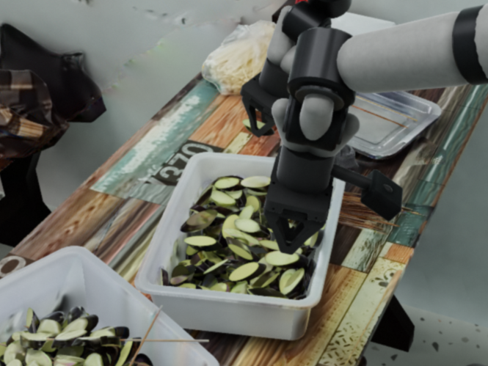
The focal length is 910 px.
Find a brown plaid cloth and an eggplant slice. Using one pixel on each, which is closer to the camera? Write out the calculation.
Brown plaid cloth: pixel (21, 111), depth ≈ 207.9 cm
Eggplant slice: pixel (243, 275), depth ≈ 122.0 cm
Depths: 122.0 < 207.9
Closer to the camera: eggplant slice
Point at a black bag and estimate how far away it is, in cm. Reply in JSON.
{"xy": [65, 74], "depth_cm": 218.2}
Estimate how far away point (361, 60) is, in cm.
78.9
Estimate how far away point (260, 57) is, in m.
1.70
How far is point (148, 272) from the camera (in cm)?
119.0
